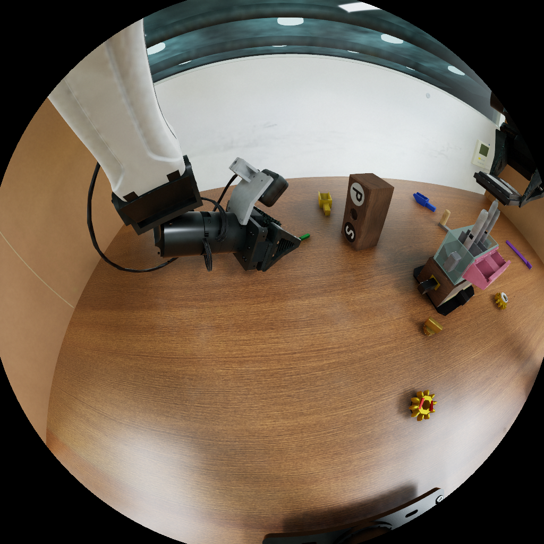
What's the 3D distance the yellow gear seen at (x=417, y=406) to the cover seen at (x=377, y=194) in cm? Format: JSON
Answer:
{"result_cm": 28.8}
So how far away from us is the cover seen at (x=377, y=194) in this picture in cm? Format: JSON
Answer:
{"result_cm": 24.7}
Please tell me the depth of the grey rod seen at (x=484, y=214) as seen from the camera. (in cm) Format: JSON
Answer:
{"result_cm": 13.6}
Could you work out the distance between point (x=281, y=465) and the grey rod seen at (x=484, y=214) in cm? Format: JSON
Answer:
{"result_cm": 38.4}
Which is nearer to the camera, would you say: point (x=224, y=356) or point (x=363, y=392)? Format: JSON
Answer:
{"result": "point (x=363, y=392)"}
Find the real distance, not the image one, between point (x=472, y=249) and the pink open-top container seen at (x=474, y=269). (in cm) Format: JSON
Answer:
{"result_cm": 5.3}
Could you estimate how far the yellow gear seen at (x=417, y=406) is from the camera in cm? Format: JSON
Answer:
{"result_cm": 14.3}
